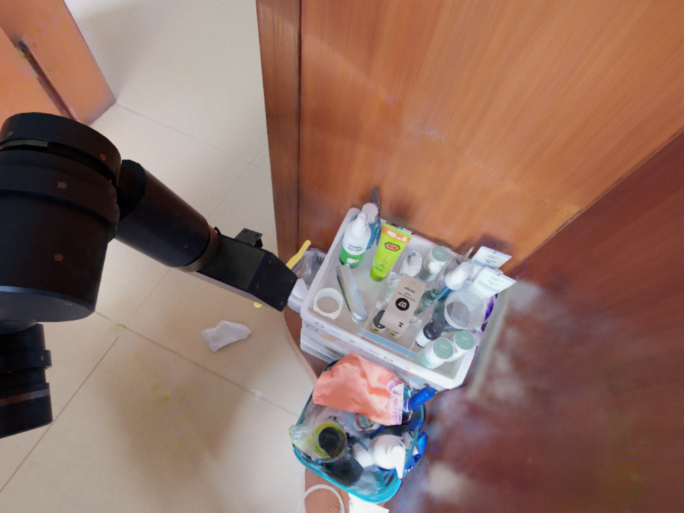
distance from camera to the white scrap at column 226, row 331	946 mm.
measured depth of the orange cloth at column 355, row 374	653 mm.
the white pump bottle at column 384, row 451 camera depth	594 mm.
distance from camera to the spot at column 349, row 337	593 mm.
